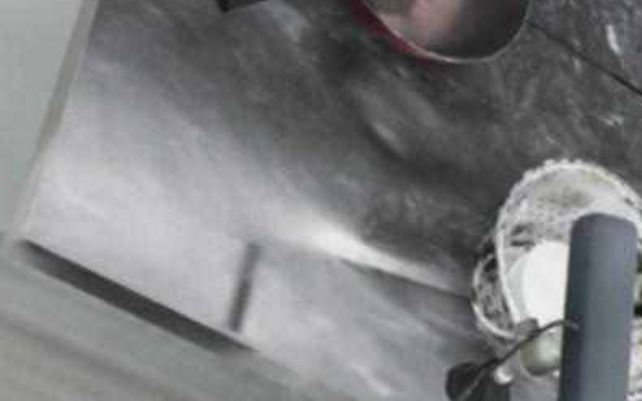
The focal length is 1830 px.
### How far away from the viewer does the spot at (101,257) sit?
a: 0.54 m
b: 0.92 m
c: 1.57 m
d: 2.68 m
c: 1.57 m

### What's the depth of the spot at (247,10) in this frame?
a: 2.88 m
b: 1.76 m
b: 1.76 m

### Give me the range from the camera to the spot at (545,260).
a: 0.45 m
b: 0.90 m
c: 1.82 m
c: 1.82 m

